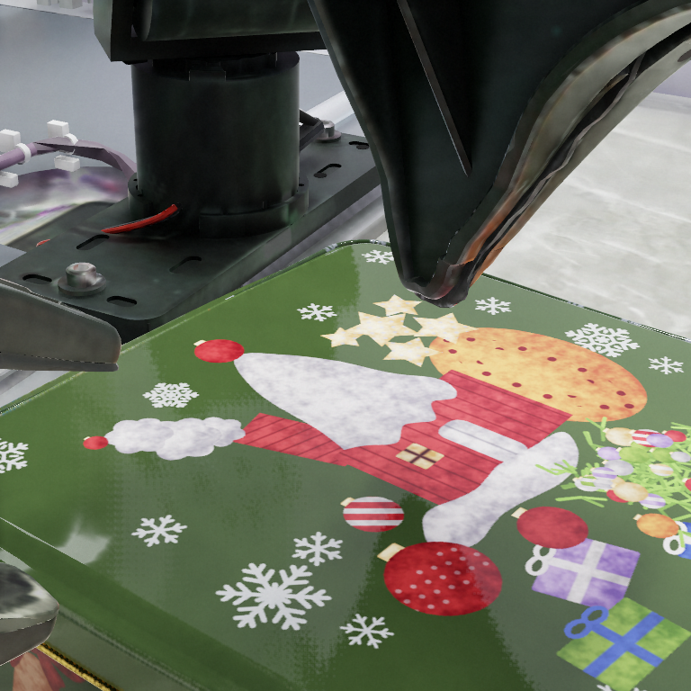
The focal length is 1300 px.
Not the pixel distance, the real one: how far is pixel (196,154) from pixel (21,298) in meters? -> Approximately 0.343 m
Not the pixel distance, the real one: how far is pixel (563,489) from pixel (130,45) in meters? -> Approximately 0.256 m
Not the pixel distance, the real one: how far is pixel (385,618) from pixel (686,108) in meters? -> Approximately 0.522 m
